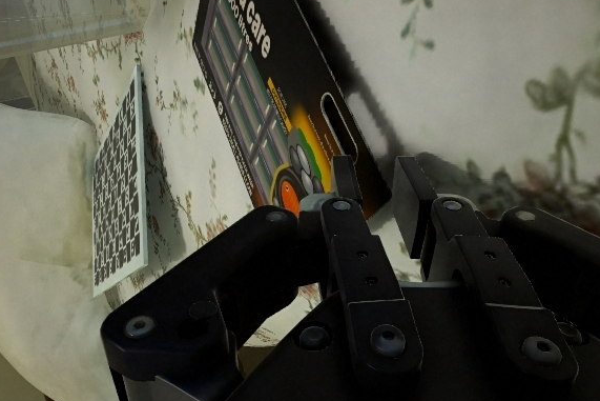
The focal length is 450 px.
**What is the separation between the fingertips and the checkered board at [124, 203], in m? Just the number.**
0.379

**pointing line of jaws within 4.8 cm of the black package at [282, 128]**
Yes

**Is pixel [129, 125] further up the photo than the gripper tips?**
Yes

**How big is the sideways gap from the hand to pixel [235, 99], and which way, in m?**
0.063 to the left

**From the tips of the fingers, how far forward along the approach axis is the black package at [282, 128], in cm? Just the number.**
6.2

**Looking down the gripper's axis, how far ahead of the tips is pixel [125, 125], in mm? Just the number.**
319

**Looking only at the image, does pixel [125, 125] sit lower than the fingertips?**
No

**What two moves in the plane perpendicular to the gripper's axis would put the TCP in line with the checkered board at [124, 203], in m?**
0.211 to the left, 0.156 down

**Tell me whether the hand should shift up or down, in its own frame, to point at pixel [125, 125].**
down

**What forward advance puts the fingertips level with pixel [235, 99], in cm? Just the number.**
11.5

